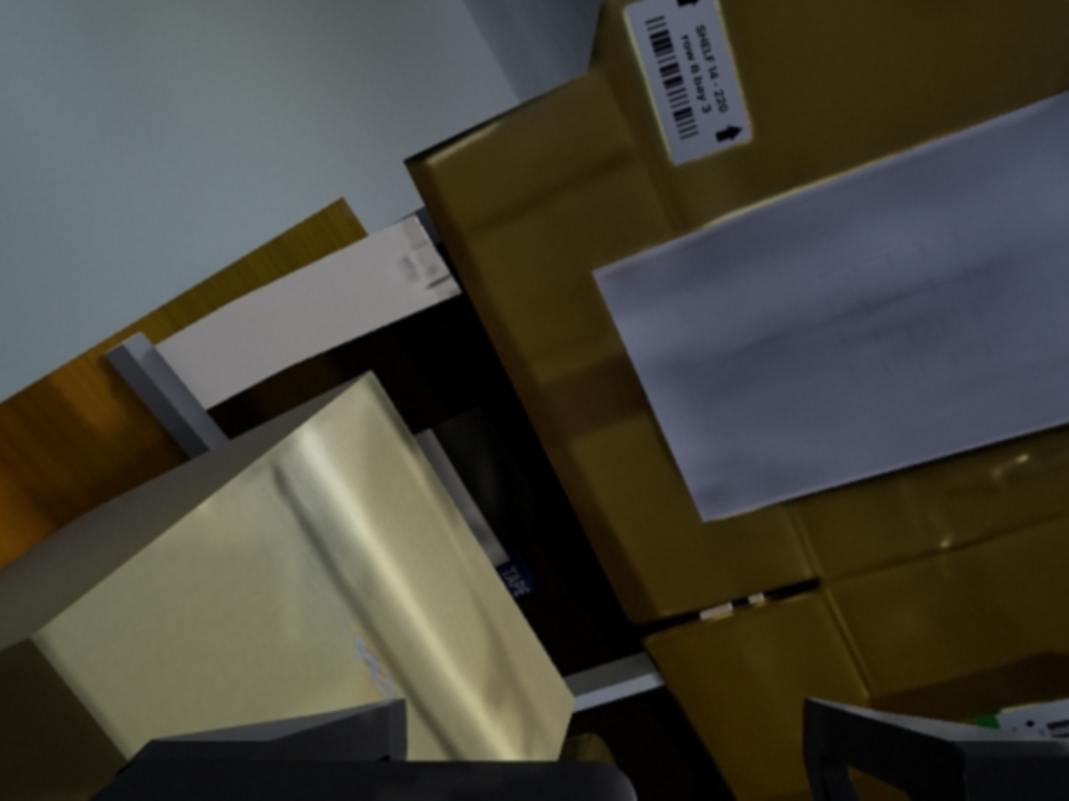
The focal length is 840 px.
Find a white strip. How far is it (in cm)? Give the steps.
Position in the image: (281, 309)
Edge pixels: (287, 275), (322, 351)
Span in pixels = sqrt((322 - 287)^2 + (351 - 275)^2) = 84 px
Physical span ≈ 6.2 cm
Depth = focal length * physical span / span in pixels = 840 * 6.2 / 84 = 62.0 cm
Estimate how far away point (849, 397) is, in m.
0.56
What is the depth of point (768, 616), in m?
0.65
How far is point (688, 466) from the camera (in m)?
0.60
